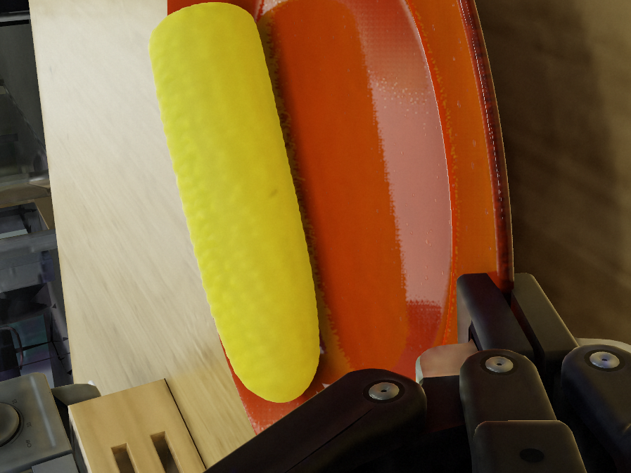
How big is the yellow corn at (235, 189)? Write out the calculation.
Actual span ≈ 14.5 cm
Edge pixels: (194, 5), (284, 402)
Span in the image = √((284 - 194)² + (402 - 5)²) = 407 px
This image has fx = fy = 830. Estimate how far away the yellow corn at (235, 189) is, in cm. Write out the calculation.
Distance from the camera = focal length · actual span / span in the image = 830 · 14.5 / 407 = 29.6 cm
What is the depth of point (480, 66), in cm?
15.4
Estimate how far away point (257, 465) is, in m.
0.103
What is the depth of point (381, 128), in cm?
24.1
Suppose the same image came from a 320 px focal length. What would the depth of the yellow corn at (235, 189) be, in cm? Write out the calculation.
Distance from the camera = focal length · actual span / span in the image = 320 · 14.5 / 407 = 11.4 cm
